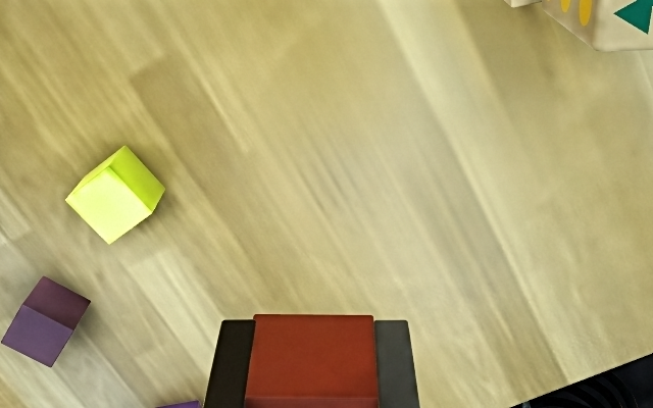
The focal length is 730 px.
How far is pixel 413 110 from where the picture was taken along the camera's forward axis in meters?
0.31

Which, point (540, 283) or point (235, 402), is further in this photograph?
point (540, 283)

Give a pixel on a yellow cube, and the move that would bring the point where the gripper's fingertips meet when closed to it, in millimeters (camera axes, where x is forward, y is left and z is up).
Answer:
(110,189), offset (145, 86, 40)

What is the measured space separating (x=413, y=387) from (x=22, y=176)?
0.25 metres

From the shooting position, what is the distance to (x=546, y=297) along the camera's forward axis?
1.143 ft

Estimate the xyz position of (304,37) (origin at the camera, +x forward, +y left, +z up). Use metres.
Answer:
(0.299, 0.009, 0.068)

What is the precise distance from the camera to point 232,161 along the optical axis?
0.32m

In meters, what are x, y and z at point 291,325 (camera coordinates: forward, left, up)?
(0.150, 0.007, -0.025)

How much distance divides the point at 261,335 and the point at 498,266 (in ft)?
0.71

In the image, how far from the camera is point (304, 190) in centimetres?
32.8

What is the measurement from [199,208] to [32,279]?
0.301ft

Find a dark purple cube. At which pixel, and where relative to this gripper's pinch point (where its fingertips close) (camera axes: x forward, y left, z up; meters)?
(40, 310), offset (0.173, 0.126, -0.014)

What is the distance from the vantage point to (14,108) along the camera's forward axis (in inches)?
12.40

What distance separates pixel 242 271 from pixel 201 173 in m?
0.05

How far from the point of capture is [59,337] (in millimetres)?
334

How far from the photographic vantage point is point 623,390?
0.46 meters

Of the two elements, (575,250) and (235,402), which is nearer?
(235,402)

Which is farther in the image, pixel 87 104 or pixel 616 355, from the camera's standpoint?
pixel 616 355

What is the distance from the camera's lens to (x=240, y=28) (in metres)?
0.30
